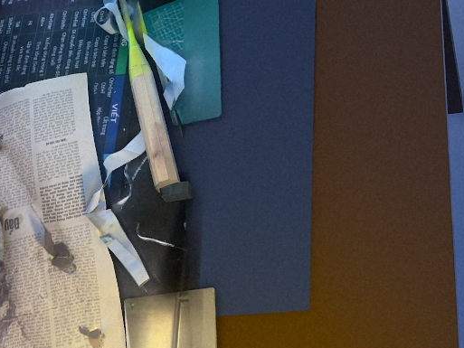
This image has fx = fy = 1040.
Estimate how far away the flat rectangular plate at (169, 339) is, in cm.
117.9
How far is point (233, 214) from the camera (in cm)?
119.3
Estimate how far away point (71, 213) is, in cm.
122.5
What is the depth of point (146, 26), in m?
1.342
